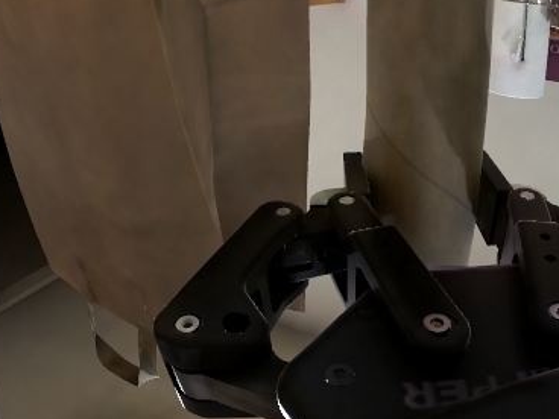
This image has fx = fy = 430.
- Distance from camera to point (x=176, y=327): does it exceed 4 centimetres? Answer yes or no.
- Yes
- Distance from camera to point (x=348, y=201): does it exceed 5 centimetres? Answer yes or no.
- Yes
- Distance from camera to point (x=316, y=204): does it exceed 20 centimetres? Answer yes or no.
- No
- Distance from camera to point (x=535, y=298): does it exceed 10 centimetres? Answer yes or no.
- No
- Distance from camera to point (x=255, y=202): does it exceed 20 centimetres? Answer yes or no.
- Yes
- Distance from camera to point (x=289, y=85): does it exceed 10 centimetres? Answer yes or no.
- Yes
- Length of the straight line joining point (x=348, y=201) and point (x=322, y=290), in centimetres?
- 187 centimetres
